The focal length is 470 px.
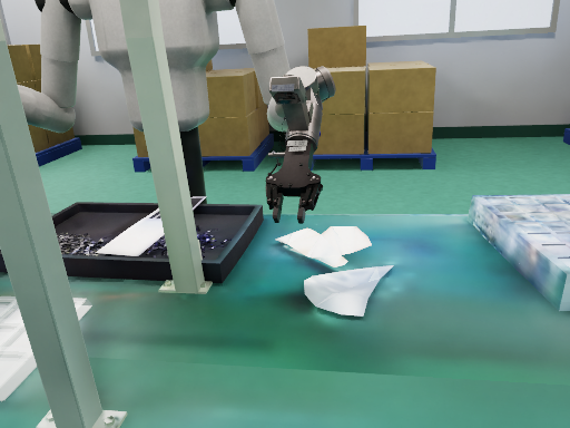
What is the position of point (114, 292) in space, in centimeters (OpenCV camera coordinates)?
(-29.1, 13.3, 80.0)

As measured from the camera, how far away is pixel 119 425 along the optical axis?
0.516 m

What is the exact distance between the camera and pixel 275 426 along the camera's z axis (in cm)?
50.6

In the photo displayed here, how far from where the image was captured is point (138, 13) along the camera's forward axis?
2.023 ft

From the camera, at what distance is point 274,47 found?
1083 mm

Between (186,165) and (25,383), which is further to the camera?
(186,165)

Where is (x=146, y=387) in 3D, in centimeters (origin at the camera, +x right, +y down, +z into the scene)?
(-16.9, 21.2, 57.4)

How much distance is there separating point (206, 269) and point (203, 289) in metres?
0.036

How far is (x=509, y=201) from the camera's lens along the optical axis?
95.4cm

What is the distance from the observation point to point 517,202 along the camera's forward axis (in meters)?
0.952

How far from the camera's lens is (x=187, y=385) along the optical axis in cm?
57.4

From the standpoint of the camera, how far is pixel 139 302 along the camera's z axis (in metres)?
0.764

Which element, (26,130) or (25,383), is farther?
(25,383)

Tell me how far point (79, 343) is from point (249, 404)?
0.652 ft

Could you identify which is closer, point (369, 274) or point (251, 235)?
point (369, 274)

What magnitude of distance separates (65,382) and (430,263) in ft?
1.999

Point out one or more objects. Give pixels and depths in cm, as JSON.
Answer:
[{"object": "folded white paper", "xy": [335, 293], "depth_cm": 74.5}, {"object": "grey metal post", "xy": [165, 157], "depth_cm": 69.0}, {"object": "long white strip", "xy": [149, 225], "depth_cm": 97.2}]

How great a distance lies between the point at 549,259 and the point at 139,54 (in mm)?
664
